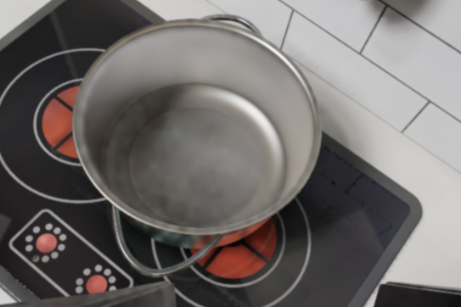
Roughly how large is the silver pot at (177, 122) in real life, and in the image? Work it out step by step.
Real span ≈ 12.0 cm
Edge pixels: (92, 183), (305, 77)
Span in the image = √((305 - 92)² + (183 - 77)²) = 238 px
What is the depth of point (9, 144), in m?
0.262
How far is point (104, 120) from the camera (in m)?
0.252
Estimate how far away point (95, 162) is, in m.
0.239
